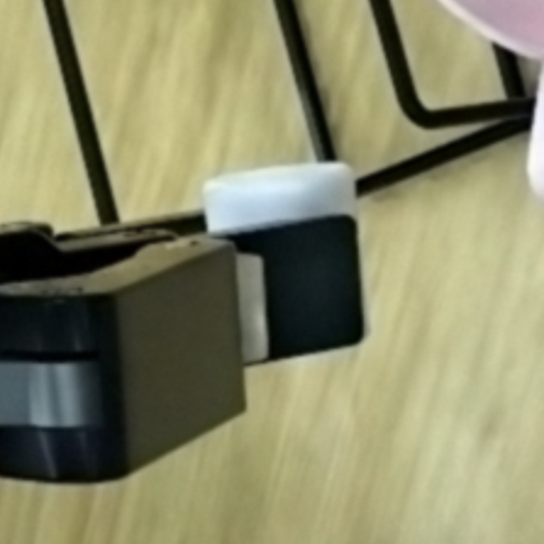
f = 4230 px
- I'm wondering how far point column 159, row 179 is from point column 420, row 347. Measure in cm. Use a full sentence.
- From point column 420, row 347 to point column 159, row 179 it is 8.7 centimetres.
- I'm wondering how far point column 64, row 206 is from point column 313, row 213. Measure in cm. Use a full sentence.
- From point column 313, row 213 to point column 64, row 206 it is 27.9 centimetres.
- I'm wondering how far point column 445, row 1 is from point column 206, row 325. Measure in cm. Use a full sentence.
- From point column 206, row 325 to point column 445, row 1 it is 11.7 centimetres.
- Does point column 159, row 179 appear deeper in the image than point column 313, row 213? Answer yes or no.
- Yes.
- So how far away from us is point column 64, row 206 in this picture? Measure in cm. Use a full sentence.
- In camera coordinates, point column 64, row 206 has a depth of 95.8 centimetres.
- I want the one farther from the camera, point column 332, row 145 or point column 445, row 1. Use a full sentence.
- Of point column 332, row 145 and point column 445, row 1, the more remote from the camera is point column 332, row 145.
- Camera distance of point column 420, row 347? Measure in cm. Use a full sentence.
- The distance between the lens and point column 420, row 347 is 87.3 centimetres.
